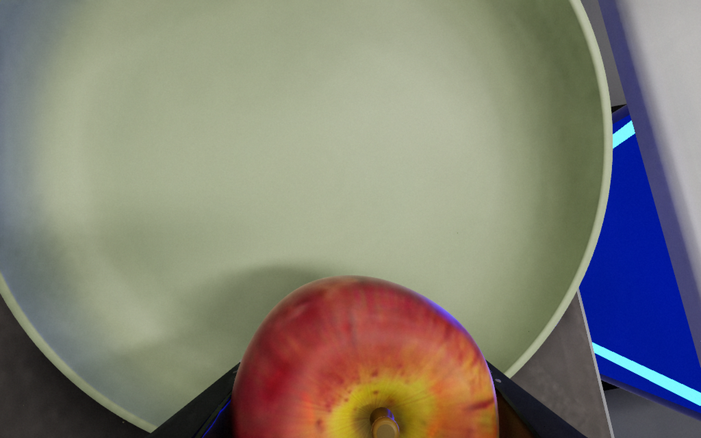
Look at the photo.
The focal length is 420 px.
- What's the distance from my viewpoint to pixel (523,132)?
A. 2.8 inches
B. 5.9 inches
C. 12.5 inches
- B.
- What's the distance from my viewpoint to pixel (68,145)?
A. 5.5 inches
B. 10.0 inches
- A.
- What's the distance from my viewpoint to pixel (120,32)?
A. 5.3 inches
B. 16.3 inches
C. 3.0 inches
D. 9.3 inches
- A.
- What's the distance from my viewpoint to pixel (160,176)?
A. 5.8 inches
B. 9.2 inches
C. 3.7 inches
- A.
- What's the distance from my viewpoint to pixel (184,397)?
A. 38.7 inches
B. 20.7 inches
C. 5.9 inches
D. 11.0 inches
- C.
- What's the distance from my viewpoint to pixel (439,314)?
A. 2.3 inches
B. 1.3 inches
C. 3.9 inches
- C.
